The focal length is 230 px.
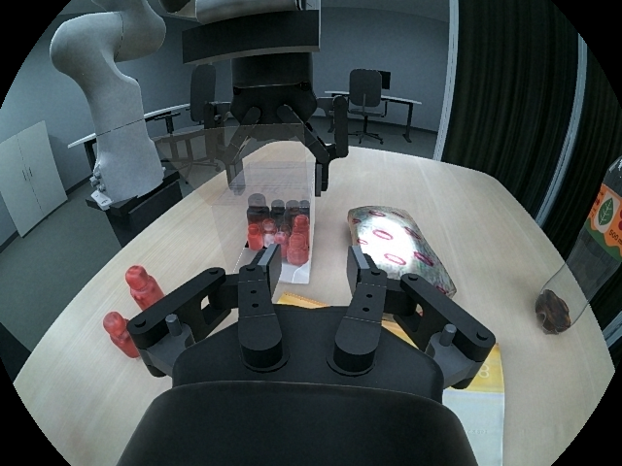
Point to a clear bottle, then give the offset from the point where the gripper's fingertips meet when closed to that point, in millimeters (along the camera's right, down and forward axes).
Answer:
(561, 292), offset (250, 42, -26)

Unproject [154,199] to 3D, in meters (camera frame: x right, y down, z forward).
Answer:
(-0.314, -0.067, 0.384)

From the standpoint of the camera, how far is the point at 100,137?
0.270 meters

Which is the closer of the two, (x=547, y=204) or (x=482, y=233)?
(x=482, y=233)

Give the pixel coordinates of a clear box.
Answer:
(235, 154)

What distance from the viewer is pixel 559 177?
42.2 cm

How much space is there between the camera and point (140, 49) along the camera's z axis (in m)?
0.252

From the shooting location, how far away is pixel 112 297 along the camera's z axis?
183 mm

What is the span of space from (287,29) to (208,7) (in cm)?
5.2

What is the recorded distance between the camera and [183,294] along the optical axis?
0.280ft

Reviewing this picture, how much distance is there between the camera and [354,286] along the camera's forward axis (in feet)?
0.412

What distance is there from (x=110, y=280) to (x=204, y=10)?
291 mm

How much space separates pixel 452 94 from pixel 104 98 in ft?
2.688

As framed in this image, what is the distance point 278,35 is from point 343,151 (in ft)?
0.404

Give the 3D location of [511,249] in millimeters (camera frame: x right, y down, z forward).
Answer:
(308, 25, 259)

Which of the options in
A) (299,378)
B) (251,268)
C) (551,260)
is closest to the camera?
(299,378)

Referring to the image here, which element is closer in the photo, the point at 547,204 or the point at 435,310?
the point at 435,310

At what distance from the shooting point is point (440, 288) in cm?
17.5

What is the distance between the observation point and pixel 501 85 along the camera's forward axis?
1.291ft
